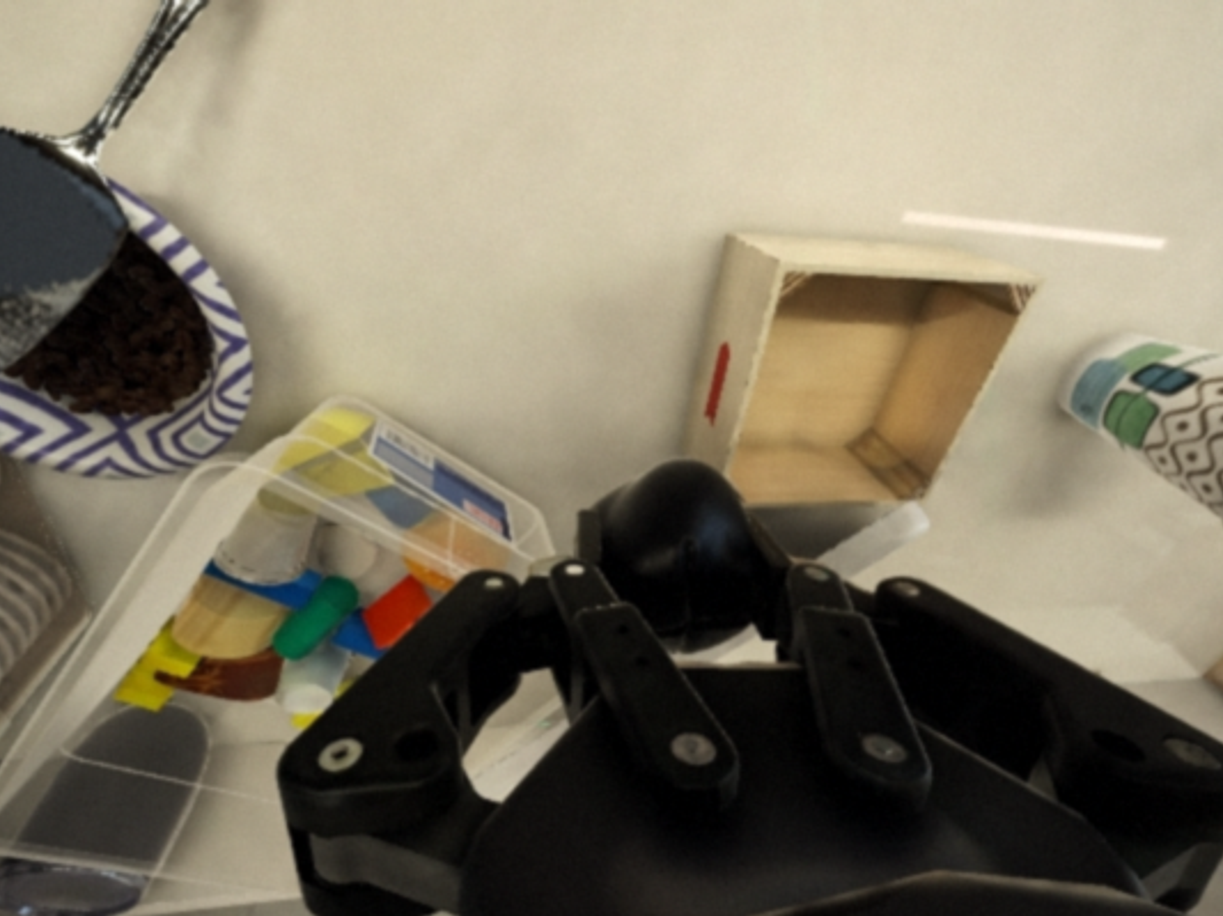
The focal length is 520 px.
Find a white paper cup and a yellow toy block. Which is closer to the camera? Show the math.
White paper cup: at (1185, 432), depth ≈ 27.9 cm
Yellow toy block: at (161, 657), depth ≈ 34.0 cm
Compare the depths: 27.9 < 34.0
Answer: white paper cup
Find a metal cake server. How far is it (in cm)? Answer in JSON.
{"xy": [47, 214], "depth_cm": 19.4}
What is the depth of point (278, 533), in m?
0.287
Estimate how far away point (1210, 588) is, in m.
0.515
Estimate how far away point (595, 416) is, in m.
0.319
